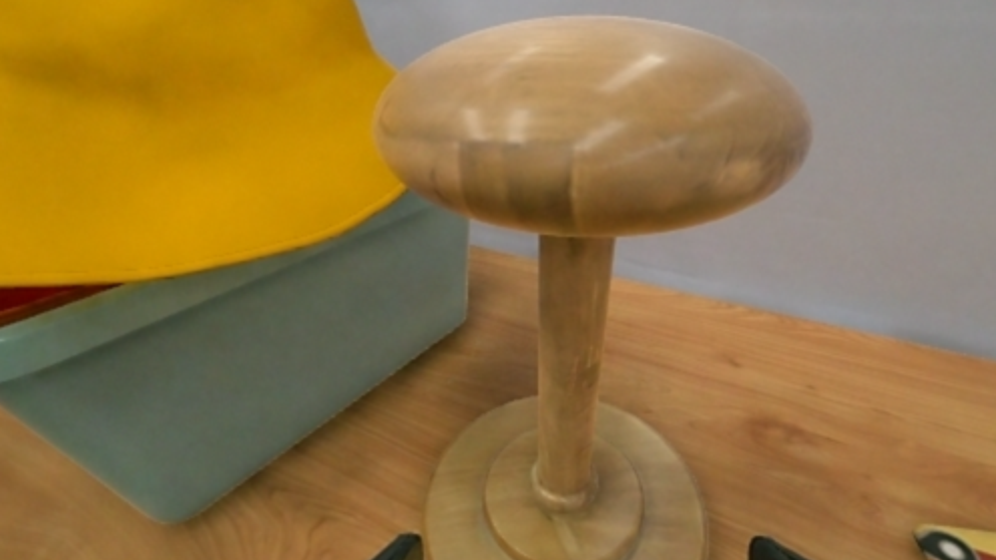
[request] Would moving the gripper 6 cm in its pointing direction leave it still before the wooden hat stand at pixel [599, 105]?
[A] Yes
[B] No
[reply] B
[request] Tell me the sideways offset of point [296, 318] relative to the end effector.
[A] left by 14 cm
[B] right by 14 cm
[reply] A
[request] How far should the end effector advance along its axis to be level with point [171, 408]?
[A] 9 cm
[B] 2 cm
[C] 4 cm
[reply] A
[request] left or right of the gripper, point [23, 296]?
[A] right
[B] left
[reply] B
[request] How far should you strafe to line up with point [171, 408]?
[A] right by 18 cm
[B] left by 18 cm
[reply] B
